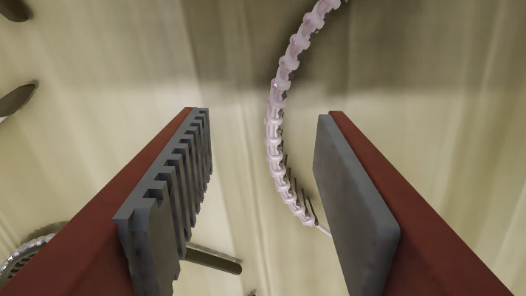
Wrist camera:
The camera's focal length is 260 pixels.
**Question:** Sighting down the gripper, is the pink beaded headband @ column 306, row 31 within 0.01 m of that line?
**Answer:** No.

